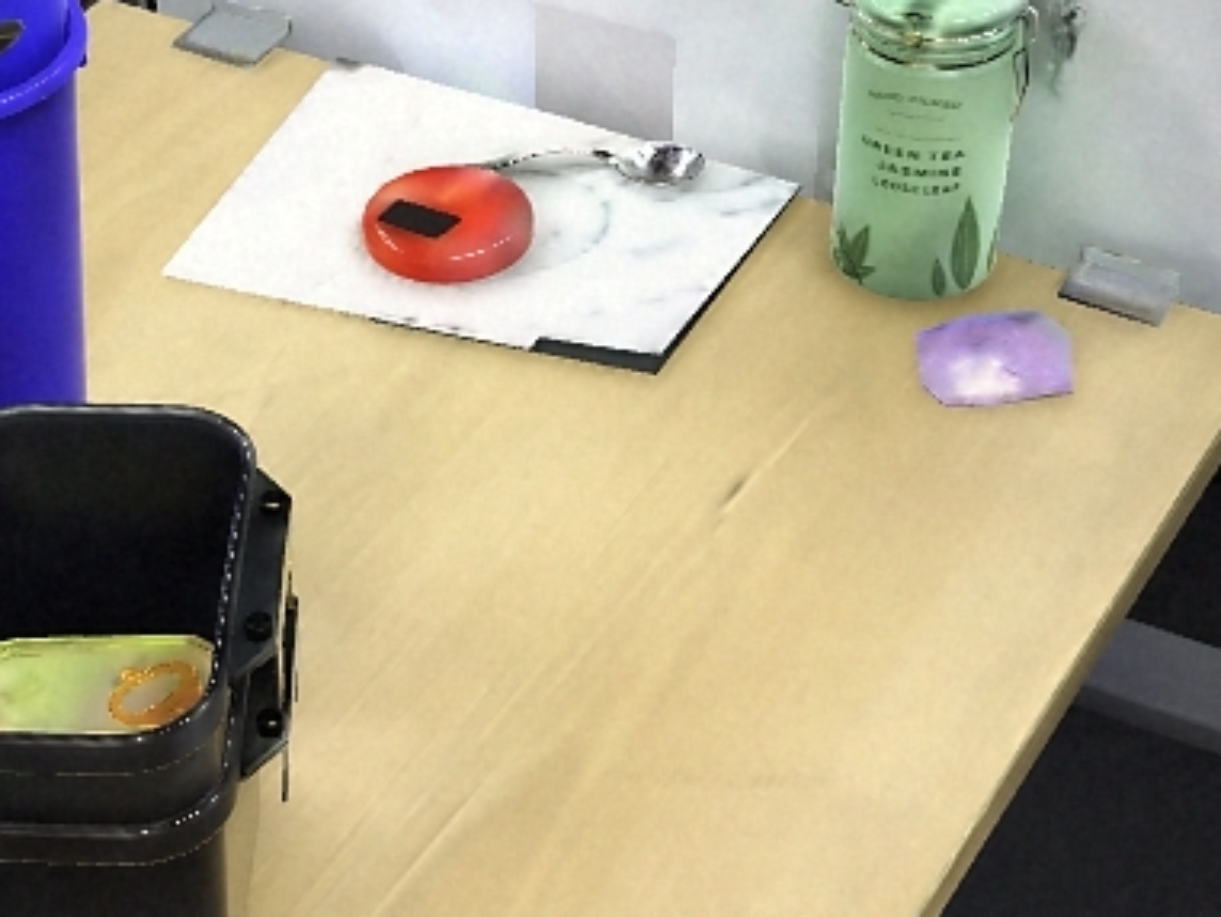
(1) which is deeper the black bin at (213, 540) or the purple slab at (995, 370)
Solution: The purple slab
(2) the red disc, width
No need to be exact.
Solution: 0.1 m
(3) How far off is the red disc from whoever took this picture? No need to be exact.
Solution: 1.6 m
(4) What's the range from the camera to the light green patterned container? No need to be exact.
Solution: 1.5 m
